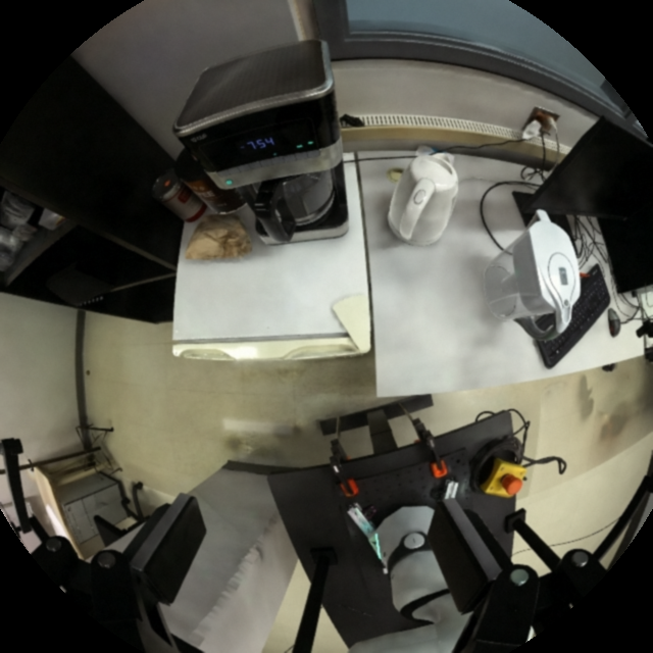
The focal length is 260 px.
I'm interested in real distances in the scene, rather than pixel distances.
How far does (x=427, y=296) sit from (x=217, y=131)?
1.921 ft

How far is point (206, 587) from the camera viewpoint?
39.6cm

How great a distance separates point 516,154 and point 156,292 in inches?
83.11

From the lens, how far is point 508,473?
15.70 inches

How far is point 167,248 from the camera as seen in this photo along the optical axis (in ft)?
1.861

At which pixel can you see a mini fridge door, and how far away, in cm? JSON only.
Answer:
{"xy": [287, 346], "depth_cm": 53.1}

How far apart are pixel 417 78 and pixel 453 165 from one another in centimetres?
32.9

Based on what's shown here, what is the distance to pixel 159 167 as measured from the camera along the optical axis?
489mm

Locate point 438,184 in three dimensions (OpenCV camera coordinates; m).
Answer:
(0.222, -0.283, 0.426)

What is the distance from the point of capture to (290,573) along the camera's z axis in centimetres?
84.5

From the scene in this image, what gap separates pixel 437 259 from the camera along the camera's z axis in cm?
63.9

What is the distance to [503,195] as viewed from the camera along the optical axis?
0.632m

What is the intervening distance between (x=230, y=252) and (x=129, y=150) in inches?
14.85

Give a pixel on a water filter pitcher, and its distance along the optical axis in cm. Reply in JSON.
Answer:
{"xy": [503, 297], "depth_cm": 50.9}

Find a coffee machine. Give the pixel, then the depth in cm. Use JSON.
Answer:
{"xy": [266, 133], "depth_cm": 23.7}

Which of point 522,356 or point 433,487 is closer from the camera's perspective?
point 433,487

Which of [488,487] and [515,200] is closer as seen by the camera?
[488,487]

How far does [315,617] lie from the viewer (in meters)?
0.263

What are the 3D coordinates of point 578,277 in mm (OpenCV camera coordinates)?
(516, -102, 341)

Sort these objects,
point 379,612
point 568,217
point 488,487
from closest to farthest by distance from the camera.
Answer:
point 488,487 < point 379,612 < point 568,217
